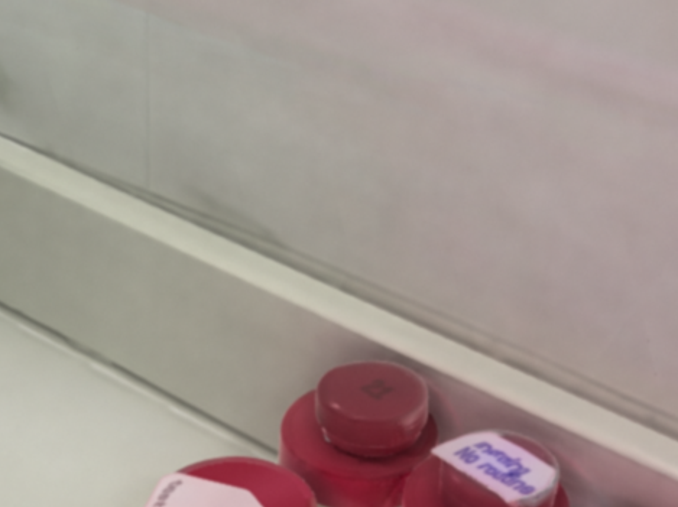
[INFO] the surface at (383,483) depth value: 22 inches
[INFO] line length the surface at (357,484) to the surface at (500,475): 2 inches
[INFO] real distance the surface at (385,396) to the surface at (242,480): 2 inches
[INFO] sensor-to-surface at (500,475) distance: 21 inches
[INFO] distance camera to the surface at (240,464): 22 inches
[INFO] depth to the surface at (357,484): 22 inches
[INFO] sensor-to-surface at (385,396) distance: 22 inches
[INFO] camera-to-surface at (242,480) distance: 22 inches
